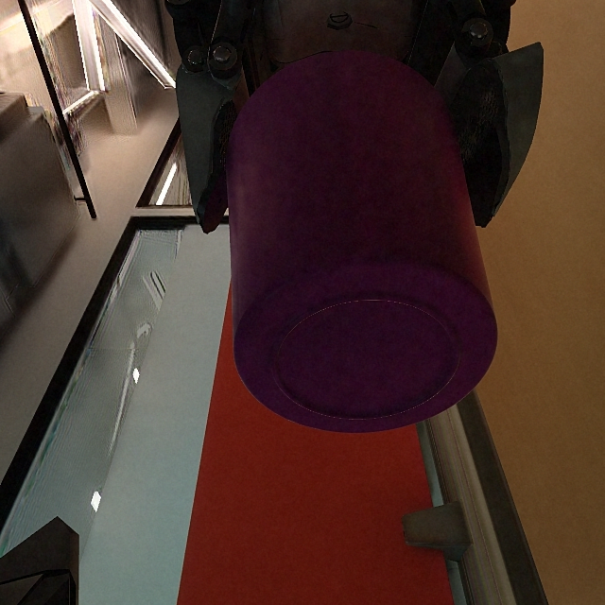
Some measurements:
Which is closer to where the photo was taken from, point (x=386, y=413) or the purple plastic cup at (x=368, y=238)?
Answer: The purple plastic cup at (x=368, y=238) is closer to the camera.
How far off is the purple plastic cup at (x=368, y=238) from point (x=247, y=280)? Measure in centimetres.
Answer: My estimate is 2.6 cm.
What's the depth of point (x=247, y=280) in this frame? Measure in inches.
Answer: I'd estimate 3.7 in.
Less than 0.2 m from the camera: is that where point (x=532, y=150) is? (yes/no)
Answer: no
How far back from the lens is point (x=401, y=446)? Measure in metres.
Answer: 0.662 m.
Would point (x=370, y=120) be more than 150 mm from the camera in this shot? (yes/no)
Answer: no
